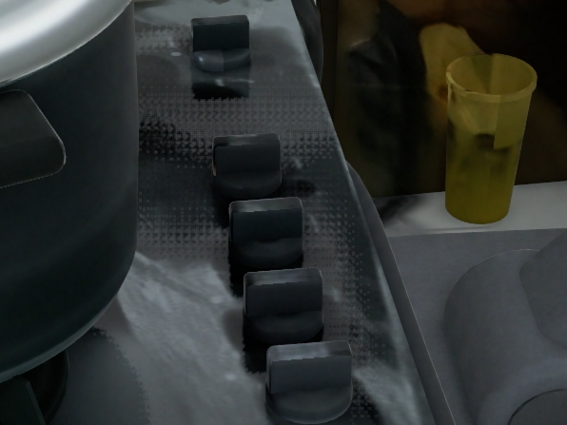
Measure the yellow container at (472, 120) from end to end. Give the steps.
Actual span ≈ 25.0 cm
Edge pixels: (491, 53), (491, 223)
Apparent span = 223 - 53 = 170 px
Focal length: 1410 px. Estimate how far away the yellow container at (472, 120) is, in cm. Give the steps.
Distance from the camera = focal length × actual span / apparent span = 1410 × 25.0 / 170 = 207.4 cm
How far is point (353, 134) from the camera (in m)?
2.103
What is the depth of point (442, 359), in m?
1.450
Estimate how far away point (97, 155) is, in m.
0.540
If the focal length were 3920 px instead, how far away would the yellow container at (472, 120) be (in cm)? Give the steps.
Distance from the camera = focal length × actual span / apparent span = 3920 × 25.0 / 170 = 576.5 cm
